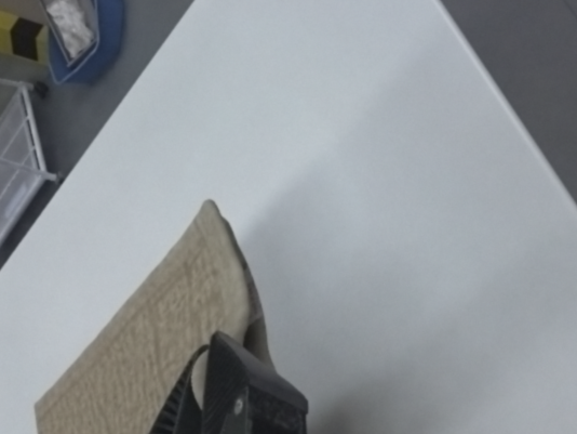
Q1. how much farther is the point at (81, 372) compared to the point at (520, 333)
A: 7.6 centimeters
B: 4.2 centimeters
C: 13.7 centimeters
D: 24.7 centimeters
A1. A

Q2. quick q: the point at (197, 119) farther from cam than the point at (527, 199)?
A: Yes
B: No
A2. A

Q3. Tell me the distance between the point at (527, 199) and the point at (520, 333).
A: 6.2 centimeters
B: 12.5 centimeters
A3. A

